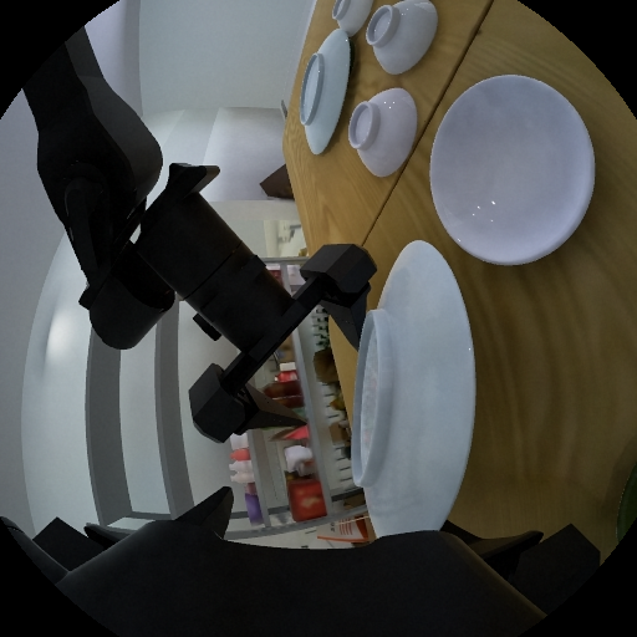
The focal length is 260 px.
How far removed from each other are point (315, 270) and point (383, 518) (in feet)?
0.566

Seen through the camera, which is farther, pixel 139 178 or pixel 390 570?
pixel 139 178

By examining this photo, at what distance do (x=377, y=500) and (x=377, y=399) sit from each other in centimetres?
6.0

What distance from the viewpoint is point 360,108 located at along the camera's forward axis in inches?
7.21

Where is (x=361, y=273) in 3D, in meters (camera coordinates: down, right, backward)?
(-0.034, 0.032, -0.191)

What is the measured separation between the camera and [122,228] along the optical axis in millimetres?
133

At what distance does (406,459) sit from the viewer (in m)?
0.088

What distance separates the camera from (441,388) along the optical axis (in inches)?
3.08

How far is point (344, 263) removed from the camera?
18.7cm

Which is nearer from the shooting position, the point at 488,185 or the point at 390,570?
the point at 390,570

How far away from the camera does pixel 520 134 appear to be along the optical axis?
0.248 feet

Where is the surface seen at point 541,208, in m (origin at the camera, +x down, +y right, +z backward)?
(-0.050, 0.100, -0.078)

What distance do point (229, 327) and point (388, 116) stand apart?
8.12 inches

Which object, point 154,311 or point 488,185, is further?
point 154,311

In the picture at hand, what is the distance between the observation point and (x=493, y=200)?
4.12 inches

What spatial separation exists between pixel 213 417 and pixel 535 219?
21.7cm

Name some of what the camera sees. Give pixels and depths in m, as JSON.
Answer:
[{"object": "upright white bowl", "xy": [490, 148], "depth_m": 0.095}]

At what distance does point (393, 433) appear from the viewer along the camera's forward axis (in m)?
0.102
